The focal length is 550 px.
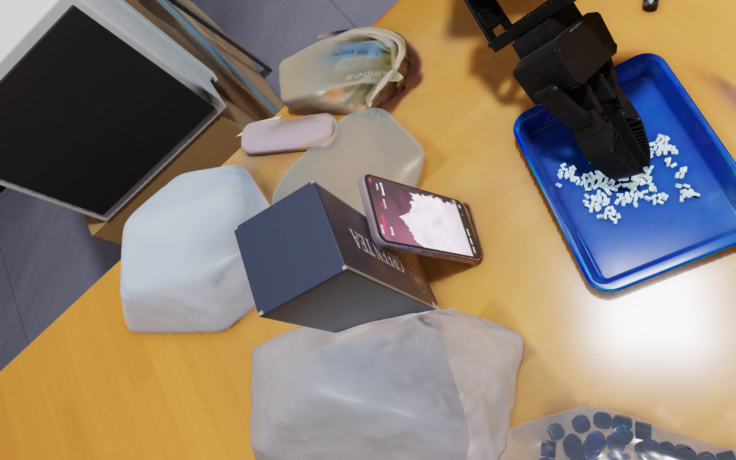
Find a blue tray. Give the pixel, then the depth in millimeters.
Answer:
(663, 103), 568 millimeters

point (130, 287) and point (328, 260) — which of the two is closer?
point (328, 260)

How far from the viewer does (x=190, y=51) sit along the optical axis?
3.923 ft

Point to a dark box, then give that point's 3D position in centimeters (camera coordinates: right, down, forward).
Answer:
(325, 264), at (-3.2, 2.6, 40.8)

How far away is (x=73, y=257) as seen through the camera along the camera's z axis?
6.524ft

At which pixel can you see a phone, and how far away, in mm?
(422, 225), 551 mm

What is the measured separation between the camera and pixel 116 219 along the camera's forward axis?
1231 millimetres

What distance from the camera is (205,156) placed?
123.5cm

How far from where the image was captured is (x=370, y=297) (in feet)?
1.557

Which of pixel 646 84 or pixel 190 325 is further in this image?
pixel 190 325

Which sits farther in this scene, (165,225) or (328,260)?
(165,225)

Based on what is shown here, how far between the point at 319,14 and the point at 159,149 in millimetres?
924

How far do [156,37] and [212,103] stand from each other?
159 millimetres

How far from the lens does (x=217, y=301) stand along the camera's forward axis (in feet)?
2.208

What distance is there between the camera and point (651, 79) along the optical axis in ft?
1.896

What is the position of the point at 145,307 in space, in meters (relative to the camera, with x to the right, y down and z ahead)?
(-0.288, 0.100, 0.708)

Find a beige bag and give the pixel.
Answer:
[315, 78]

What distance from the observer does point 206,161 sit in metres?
1.249

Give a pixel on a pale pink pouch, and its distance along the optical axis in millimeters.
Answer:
(270,140), 752 millimeters

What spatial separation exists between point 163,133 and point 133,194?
0.176 meters

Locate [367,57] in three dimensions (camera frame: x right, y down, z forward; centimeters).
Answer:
(-0.1, -21.8, 69.0)

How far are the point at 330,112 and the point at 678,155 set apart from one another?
415 millimetres
